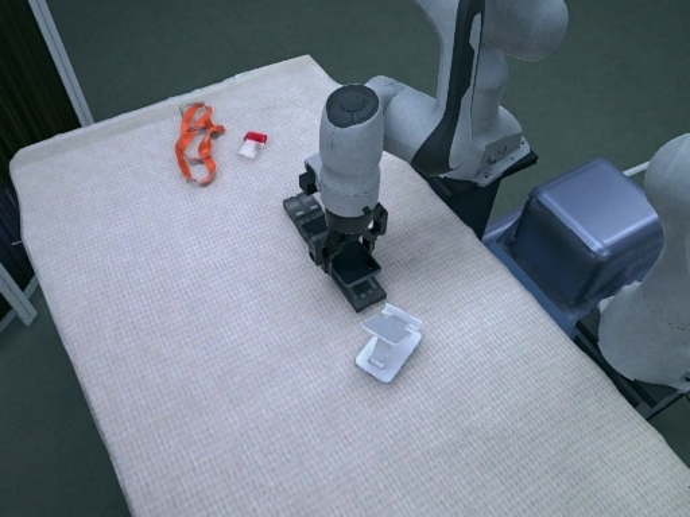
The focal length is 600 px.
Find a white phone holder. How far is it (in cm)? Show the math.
Pixel: (379, 362)
Opposite edges: (364, 371), (404, 312)
Span in pixels = √((404 - 364)² + (371 - 312)²) = 71 px
Actual span ≈ 11.3 cm
Distance = focal length × actual span / span in pixels = 600 × 11.3 / 71 = 95.5 cm
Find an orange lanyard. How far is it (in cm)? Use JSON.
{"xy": [185, 123], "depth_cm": 127.4}
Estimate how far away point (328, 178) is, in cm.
84.3
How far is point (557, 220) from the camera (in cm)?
113.1
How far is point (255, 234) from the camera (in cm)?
111.5
